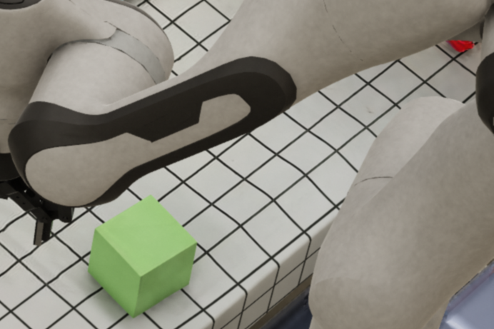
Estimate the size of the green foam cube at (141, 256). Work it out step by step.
Actual size ~ 9.9 cm
Edge pixels: (105, 290), (178, 222)
Size in the image = sqrt((178 - 105)**2 + (290 - 222)**2) = 100 px
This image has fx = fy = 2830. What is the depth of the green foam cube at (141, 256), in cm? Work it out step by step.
Distance = focal length * actual size / size in the image = 2830 * 9.9 / 100 = 280.2 cm
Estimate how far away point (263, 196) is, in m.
2.84
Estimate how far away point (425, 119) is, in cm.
240.2
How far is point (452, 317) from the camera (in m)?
2.75
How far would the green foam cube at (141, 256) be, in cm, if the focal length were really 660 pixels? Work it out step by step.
Distance = focal length * actual size / size in the image = 660 * 9.9 / 100 = 65.3 cm
